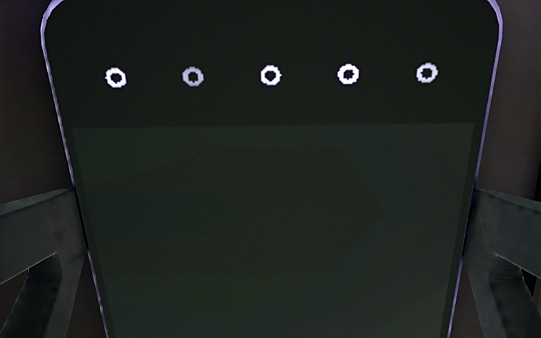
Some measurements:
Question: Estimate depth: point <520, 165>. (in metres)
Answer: approximately 0.161m

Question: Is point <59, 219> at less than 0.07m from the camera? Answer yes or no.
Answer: no

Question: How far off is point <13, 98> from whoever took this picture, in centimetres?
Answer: approximately 15.3cm

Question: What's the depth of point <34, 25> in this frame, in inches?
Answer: approximately 5.7in

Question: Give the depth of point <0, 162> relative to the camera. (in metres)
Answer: approximately 0.160m

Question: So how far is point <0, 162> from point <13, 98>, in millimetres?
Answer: approximately 18mm

